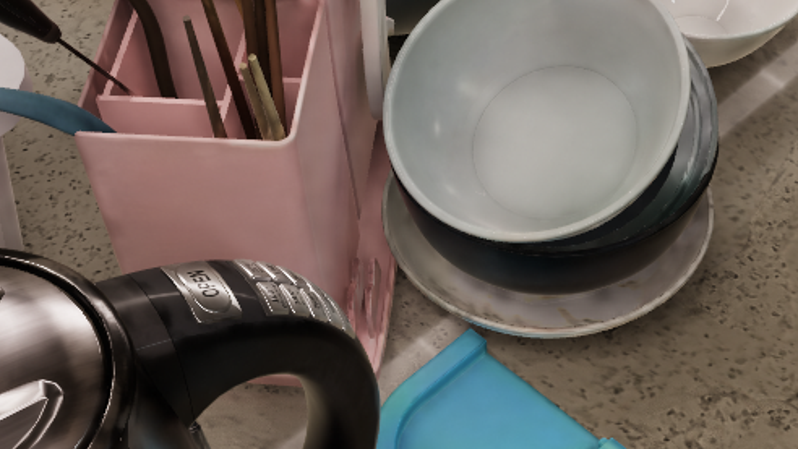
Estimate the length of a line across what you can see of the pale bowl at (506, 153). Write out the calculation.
Physical span ≈ 15.2 cm
Edges: (384, 99), (688, 99)
Apparent span = 688 - 384 = 304 px
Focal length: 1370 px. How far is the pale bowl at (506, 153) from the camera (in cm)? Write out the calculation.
Distance = focal length × physical span / apparent span = 1370 × 15.2 / 304 = 68.5 cm
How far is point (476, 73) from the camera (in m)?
0.721
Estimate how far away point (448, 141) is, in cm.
71.6
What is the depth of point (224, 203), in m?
0.605
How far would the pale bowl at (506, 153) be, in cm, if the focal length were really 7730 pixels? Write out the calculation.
Distance = focal length × physical span / apparent span = 7730 × 15.2 / 304 = 386.5 cm
